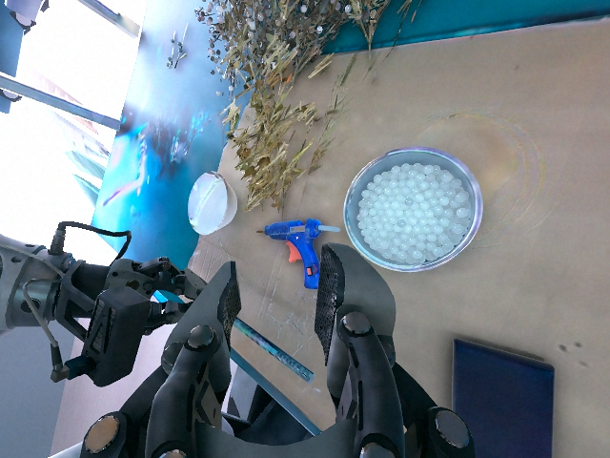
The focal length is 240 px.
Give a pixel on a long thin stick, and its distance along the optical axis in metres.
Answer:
(277, 352), 0.252 metres

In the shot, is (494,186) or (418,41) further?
(418,41)

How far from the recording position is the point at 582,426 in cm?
22.9

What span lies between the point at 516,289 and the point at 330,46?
0.416m

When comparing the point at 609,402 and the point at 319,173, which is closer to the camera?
the point at 609,402

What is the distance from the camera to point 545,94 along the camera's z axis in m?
0.261

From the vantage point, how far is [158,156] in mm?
669

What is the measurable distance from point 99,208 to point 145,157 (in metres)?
0.384

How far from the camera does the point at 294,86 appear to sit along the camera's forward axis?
0.423 metres

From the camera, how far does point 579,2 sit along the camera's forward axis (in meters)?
0.262

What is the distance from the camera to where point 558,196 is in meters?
0.250

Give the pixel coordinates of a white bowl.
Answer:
[222,200]

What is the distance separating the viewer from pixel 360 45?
375 mm

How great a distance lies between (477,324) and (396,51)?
0.346 m

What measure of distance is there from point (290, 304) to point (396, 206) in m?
0.218

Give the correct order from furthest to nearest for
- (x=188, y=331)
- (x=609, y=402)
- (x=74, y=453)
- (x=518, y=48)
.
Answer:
(x=74, y=453) → (x=518, y=48) → (x=609, y=402) → (x=188, y=331)

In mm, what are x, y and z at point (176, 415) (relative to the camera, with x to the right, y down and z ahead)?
(-30, 42, 53)

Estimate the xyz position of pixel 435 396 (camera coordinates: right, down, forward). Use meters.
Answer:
(0.138, 0.182, 0.281)

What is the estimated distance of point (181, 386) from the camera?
58mm
